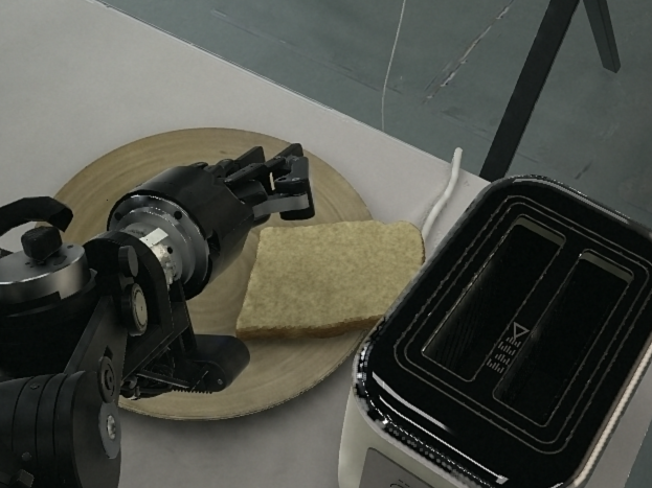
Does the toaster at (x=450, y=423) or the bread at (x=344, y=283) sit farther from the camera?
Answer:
the bread
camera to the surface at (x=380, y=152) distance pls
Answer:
0.882 m
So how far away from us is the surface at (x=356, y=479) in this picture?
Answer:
0.599 m
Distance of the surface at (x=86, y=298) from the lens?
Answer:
0.438 m
